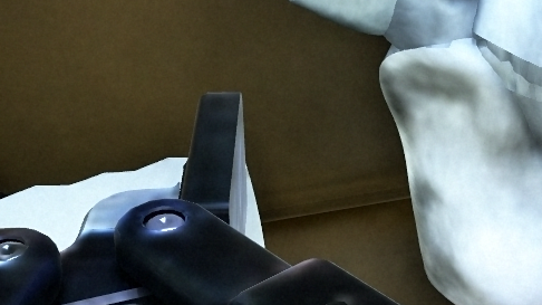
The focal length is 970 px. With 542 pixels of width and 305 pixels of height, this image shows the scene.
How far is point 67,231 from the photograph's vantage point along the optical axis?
0.300m

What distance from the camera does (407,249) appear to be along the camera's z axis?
0.335 metres

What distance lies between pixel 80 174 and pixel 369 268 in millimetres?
109

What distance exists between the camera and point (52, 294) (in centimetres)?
10.7

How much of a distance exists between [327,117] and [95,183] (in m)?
0.079

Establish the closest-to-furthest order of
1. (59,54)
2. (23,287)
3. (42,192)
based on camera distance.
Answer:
(23,287)
(42,192)
(59,54)

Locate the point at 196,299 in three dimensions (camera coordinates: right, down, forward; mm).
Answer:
(-8, 15, 101)

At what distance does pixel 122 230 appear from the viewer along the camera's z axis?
112 mm

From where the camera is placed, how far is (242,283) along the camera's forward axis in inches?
3.99

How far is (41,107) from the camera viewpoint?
34.6 cm

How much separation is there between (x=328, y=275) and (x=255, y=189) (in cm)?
24.5

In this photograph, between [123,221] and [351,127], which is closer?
[123,221]

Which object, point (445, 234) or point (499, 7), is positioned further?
point (445, 234)

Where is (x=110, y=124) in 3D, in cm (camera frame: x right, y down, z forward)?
(-5.6, -1.0, 34.2)

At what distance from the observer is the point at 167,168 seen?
31.0cm

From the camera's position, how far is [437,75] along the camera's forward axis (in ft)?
0.906

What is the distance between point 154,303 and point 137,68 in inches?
8.89
